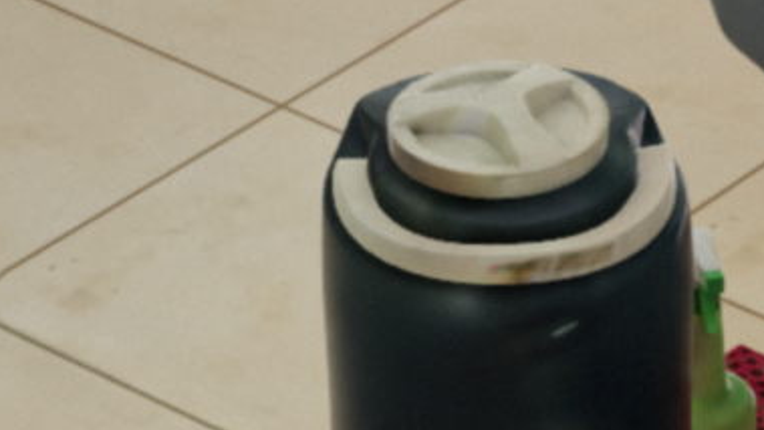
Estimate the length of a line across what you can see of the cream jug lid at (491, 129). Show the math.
True size ≈ 14.4 cm
Edge pixels: (387, 129), (608, 129)
Size in the image = 608 − 387 = 221 px
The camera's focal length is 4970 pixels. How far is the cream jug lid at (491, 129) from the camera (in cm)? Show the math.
Depth = focal length × true size ÷ size in the image = 4970 × 14.4 ÷ 221 = 323.8 cm
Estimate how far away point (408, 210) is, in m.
3.219
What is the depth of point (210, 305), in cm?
524.9
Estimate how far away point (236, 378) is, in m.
5.131
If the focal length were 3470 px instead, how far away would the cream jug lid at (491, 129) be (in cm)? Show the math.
Depth = focal length × true size ÷ size in the image = 3470 × 14.4 ÷ 221 = 226.1 cm
